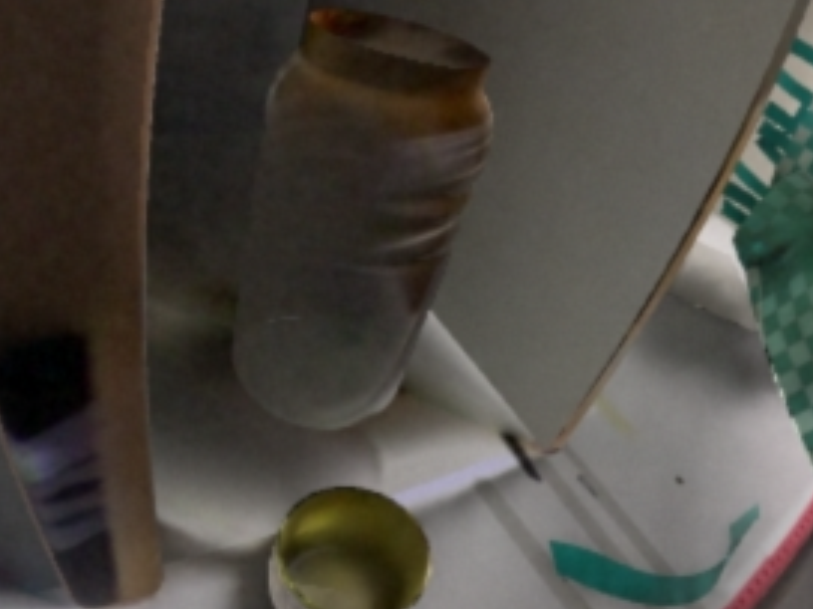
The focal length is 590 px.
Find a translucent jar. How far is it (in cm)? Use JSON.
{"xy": [381, 132], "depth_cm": 17.6}
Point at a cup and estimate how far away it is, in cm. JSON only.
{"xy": [348, 580], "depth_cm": 20.3}
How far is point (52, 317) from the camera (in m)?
0.091
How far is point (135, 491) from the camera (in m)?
0.133
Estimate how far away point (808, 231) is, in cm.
29.6
